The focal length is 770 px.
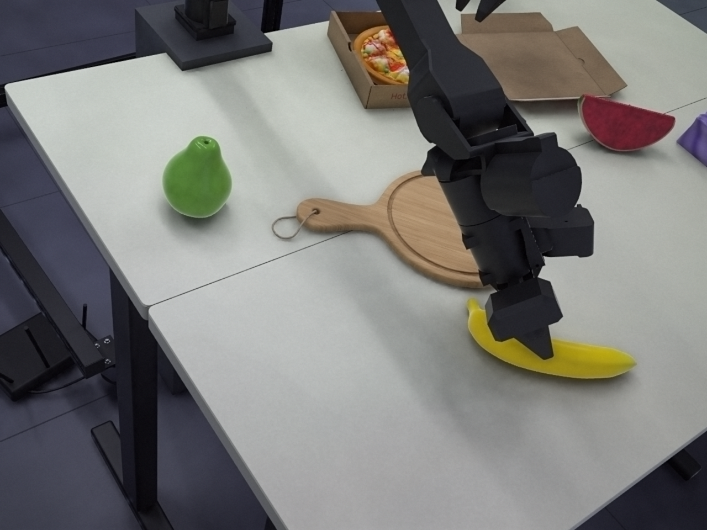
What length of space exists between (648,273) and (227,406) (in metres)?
0.53

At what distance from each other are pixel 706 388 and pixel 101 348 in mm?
1116

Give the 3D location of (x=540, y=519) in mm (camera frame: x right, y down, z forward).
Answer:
(163, 223, 675)

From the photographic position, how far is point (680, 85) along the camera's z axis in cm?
124.9

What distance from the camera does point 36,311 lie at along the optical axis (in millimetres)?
1663

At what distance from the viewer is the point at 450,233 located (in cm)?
88.9

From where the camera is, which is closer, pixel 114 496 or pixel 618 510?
pixel 114 496

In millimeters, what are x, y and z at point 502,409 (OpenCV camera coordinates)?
(144, 140, 747)

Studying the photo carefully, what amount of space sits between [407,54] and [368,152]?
0.29 metres

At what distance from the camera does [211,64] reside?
3.429 feet

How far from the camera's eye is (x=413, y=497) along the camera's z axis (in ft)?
2.19

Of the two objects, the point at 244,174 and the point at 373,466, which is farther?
the point at 244,174

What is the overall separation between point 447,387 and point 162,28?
64.2 cm

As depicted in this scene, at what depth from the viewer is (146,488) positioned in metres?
1.33

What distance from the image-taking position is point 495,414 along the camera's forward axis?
742 millimetres

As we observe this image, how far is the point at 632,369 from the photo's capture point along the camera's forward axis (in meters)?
0.81

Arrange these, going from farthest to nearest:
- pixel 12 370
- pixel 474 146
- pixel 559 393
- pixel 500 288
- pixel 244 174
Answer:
pixel 12 370
pixel 244 174
pixel 559 393
pixel 500 288
pixel 474 146

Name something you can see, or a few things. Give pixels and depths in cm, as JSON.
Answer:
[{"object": "red watermelon slice", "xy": [610, 130], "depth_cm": 106.4}, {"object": "green pear", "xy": [183, 187], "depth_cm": 80.2}]
